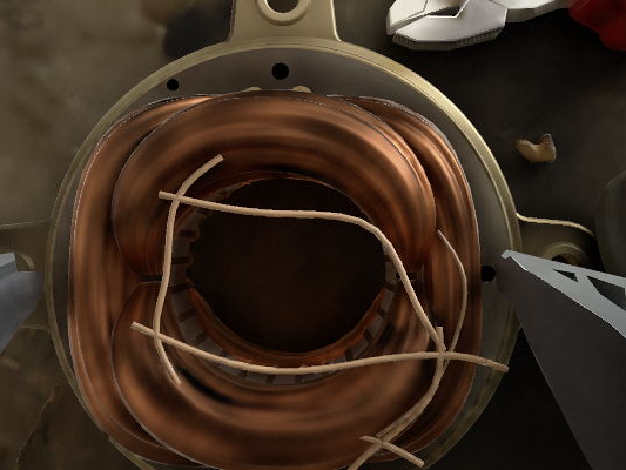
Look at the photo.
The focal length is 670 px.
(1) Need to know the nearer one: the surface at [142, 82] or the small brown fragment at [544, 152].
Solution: the surface at [142, 82]
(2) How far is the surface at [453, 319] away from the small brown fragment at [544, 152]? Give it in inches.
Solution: 3.1 in
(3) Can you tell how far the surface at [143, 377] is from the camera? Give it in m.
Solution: 0.104 m
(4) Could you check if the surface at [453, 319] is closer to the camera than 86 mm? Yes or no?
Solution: no
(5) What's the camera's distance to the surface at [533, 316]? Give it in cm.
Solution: 9.7 cm
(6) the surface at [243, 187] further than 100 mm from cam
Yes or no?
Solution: yes
